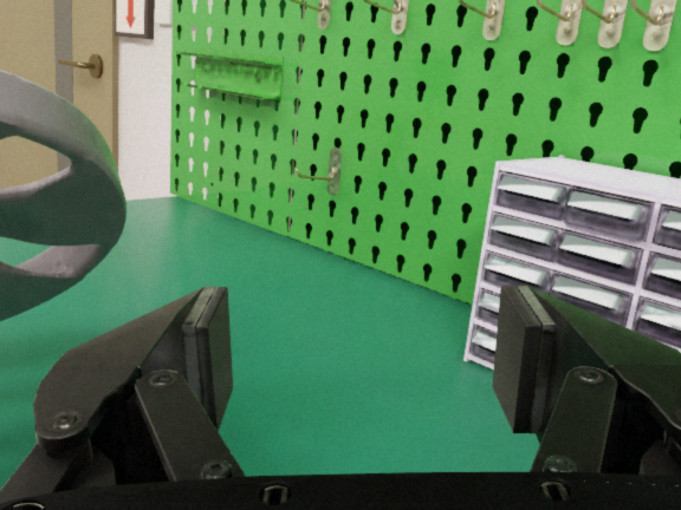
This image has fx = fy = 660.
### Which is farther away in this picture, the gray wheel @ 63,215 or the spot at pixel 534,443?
The spot at pixel 534,443.

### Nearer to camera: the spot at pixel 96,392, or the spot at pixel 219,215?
The spot at pixel 96,392.

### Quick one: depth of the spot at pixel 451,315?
87 cm.

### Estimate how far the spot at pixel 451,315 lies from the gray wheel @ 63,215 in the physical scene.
56 cm.

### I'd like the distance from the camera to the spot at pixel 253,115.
117 cm.

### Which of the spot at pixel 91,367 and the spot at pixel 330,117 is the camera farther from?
The spot at pixel 330,117.

